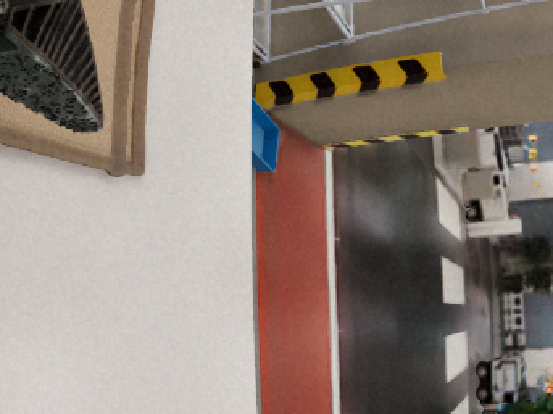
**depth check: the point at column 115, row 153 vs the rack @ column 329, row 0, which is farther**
rack @ column 329, row 0

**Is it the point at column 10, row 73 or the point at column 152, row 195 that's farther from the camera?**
point at column 152, row 195

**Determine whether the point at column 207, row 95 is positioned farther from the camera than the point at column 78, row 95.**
yes

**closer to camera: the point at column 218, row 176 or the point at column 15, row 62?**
point at column 15, row 62

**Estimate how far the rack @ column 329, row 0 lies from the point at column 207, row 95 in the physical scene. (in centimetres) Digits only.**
160.4

